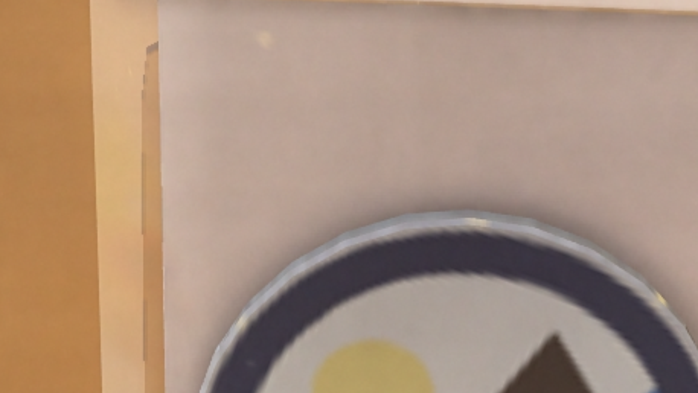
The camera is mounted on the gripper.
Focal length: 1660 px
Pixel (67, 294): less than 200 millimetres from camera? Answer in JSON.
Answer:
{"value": true}
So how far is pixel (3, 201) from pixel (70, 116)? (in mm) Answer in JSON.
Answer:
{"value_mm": 9}
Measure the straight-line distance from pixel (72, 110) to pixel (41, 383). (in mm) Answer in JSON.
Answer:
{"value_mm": 24}
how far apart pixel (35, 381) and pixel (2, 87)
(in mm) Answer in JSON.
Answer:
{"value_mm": 26}
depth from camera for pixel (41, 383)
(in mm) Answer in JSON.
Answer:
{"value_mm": 144}
